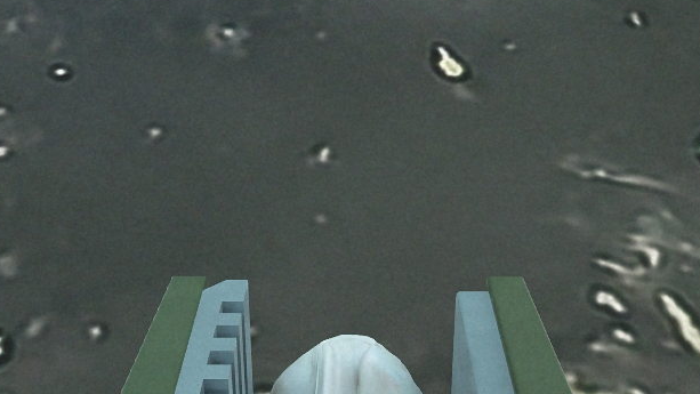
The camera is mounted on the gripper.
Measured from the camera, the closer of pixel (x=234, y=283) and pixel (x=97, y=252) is pixel (x=234, y=283).
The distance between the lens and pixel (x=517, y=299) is 9.0 centimetres.
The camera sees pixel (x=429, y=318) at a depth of 20.0 centimetres.
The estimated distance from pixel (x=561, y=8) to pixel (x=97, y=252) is 12.6 centimetres.
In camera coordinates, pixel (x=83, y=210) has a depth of 21.7 centimetres.
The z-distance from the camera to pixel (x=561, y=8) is 24.2 centimetres.
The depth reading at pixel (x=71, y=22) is 24.7 centimetres.
